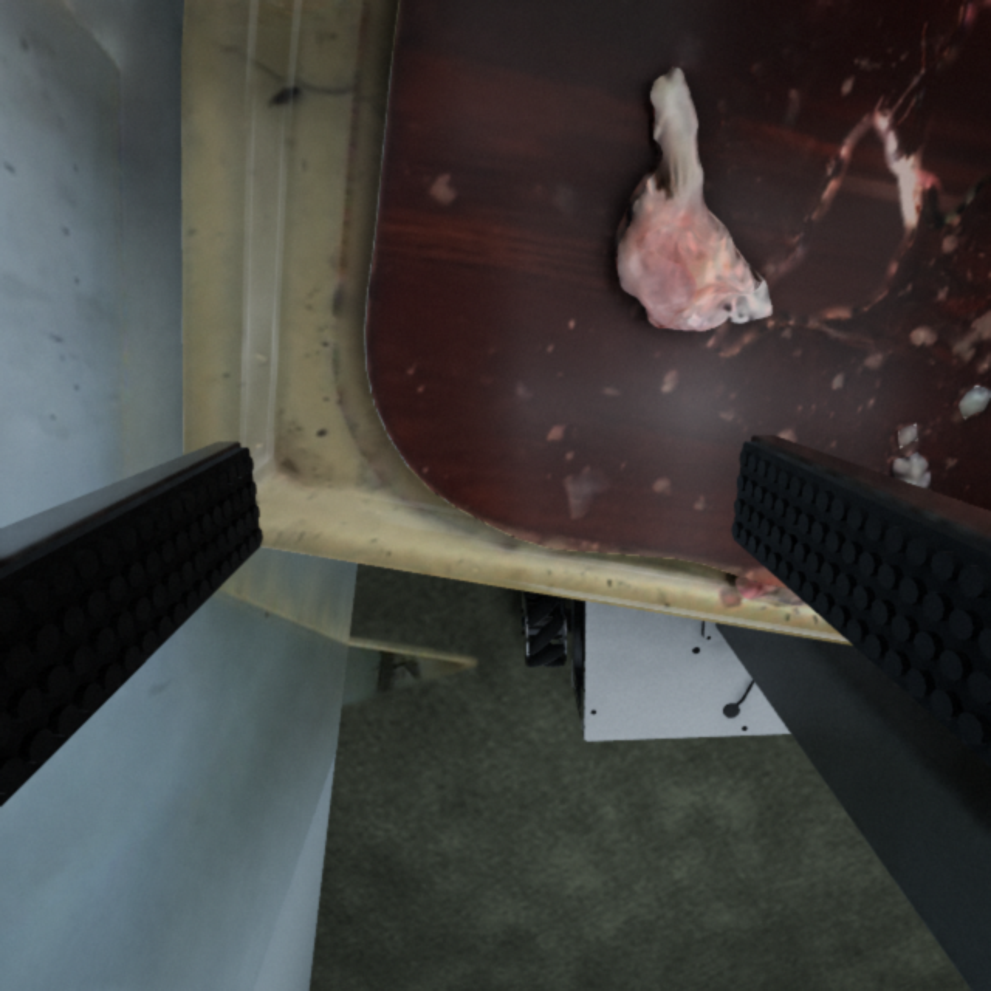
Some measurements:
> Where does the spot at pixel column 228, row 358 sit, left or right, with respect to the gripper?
Left
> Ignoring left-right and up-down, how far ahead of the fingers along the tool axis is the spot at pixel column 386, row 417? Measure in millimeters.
124 mm
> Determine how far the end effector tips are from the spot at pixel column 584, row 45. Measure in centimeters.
17.9 cm
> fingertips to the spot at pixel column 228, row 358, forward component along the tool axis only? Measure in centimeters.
13.9 cm
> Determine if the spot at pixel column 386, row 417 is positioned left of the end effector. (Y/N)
Y
